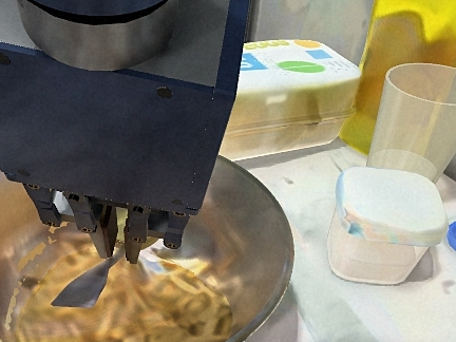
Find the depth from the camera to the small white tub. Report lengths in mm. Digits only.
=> 348
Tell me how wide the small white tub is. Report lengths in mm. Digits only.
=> 87
